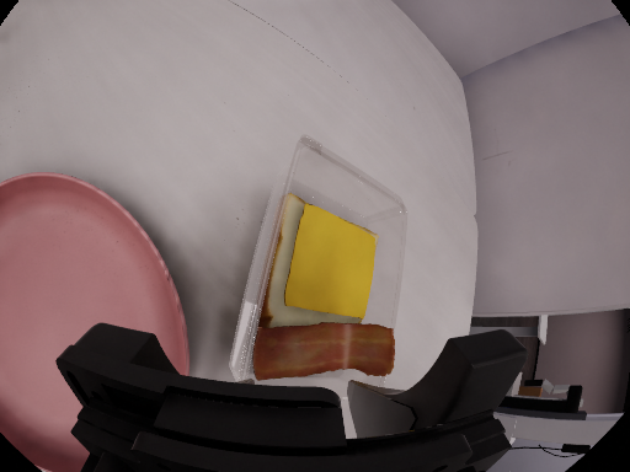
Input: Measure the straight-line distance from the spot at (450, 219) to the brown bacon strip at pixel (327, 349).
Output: I'd say 34.8 centimeters.
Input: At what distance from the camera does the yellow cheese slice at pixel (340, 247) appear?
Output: The camera is 22.4 centimeters from the yellow cheese slice at pixel (340, 247).
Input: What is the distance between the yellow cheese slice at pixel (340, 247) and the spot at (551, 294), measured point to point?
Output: The distance is about 42.2 centimeters.
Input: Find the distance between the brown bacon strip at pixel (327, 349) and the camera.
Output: Looks like 20.7 centimeters.
